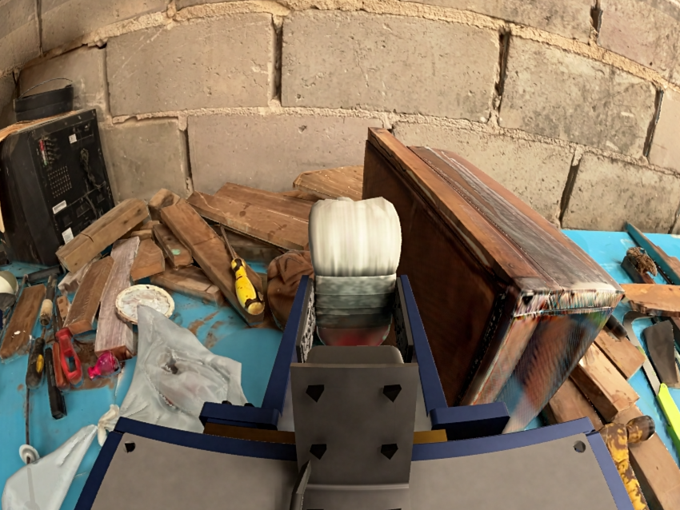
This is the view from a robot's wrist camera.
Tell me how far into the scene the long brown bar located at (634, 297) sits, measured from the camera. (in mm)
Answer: 413mm
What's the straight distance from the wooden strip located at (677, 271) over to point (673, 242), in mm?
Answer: 208mm
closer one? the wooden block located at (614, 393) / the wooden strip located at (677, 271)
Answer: The wooden block
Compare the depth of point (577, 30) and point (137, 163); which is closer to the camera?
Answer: Point (577, 30)
